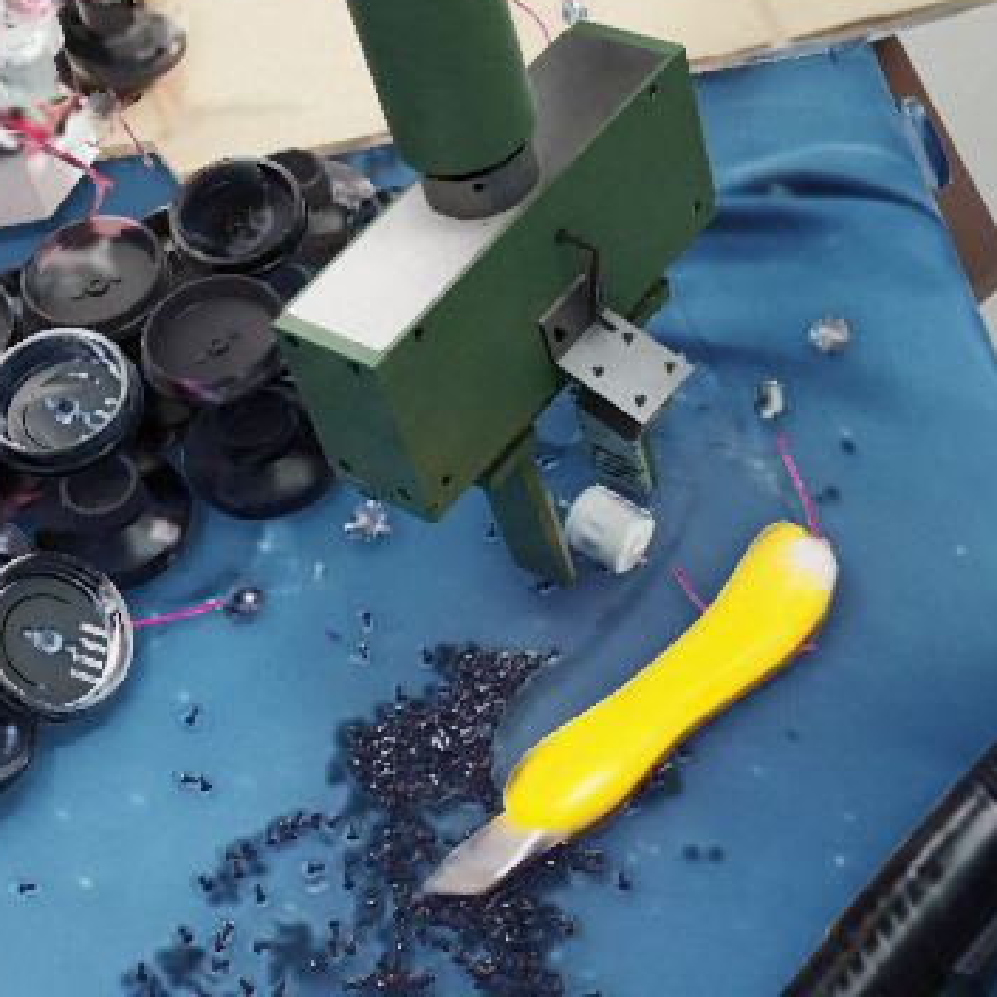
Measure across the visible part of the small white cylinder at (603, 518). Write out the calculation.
Actual span ≈ 2.4 cm
Opposite edges: (583, 553), (617, 494)
Span in the image = sqrt((617 - 583)^2 + (553 - 494)^2) = 68 px
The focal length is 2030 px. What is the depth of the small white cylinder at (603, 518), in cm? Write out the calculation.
Distance = focal length * actual span / span in the image = 2030 * 2.4 / 68 = 71.6 cm
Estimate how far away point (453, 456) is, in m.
0.616
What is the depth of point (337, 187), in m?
0.839
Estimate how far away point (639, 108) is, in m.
0.624
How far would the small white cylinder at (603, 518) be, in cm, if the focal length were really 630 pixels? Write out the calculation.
Distance = focal length * actual span / span in the image = 630 * 2.4 / 68 = 22.2 cm
